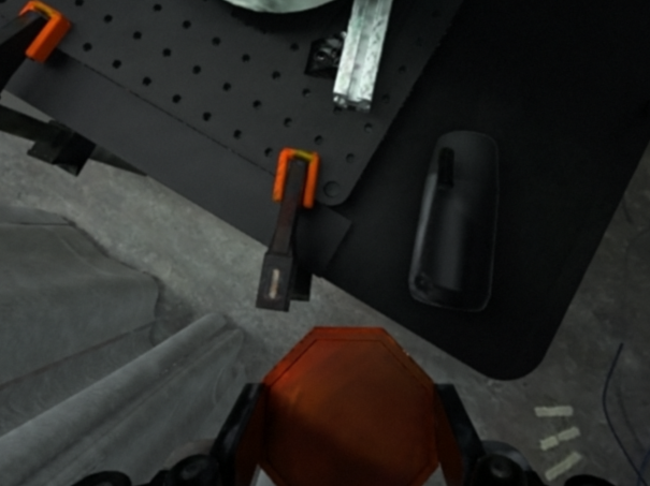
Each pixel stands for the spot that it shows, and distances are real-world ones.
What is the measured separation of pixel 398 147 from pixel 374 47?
7.5cm

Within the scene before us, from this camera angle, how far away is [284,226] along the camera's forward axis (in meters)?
0.233

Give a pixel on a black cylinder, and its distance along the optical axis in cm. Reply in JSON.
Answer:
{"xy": [457, 188], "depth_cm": 22.8}

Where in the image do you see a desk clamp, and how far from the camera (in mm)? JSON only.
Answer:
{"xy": [283, 286], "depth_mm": 232}

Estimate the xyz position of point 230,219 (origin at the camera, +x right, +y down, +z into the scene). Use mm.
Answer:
(-65, -21, 280)

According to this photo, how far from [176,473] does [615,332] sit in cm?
131.9

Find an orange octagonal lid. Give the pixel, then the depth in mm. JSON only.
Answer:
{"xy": [318, 395], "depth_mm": 148}

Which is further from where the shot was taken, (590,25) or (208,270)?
(208,270)

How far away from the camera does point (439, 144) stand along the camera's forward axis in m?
0.244

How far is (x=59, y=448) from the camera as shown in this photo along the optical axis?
48.5cm

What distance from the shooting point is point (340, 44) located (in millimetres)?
234

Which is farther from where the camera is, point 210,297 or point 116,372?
point 210,297

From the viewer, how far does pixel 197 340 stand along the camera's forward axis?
2.933 feet

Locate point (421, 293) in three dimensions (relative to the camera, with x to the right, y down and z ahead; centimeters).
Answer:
(6.1, 2.7, 23.8)

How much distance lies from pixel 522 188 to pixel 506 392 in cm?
100.9

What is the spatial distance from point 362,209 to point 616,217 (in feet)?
3.797

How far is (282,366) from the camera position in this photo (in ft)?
0.486

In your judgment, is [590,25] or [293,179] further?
[590,25]

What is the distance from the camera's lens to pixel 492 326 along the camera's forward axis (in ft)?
0.904

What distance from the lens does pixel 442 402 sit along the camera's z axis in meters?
0.131
